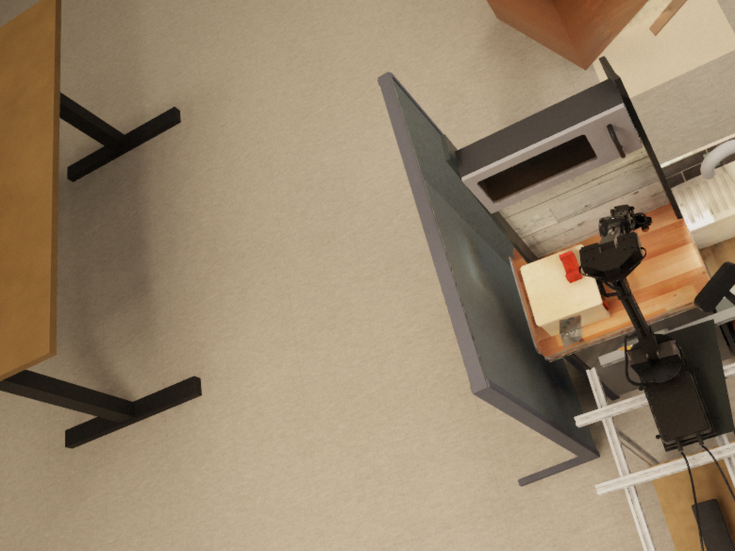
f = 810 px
What is the range offset of the point at (728, 326) behind the microwave door at (513, 170)? (in cm) A rough figure will do.
46cm
Compared with the point at (459, 185), is the point at (326, 35) closer to the camera? Return a boolean.
false
How far is the point at (42, 230) from where the picture was taken? (in cm) A rough figure will do.
259cm
Estimate the camera's range to the point at (174, 367). (in cm) A rough figure will do.
312cm
Estimate the camera's range to the point at (365, 268). (in cm) A rough figure will do.
283cm
Say the depth of the point at (264, 536). (in cm) A rough figure will do.
265cm
If you stretched a string from the microwave door at (513, 170) straight to the point at (728, 326), how long would it be? (in cm) A rough figure will do.
84cm
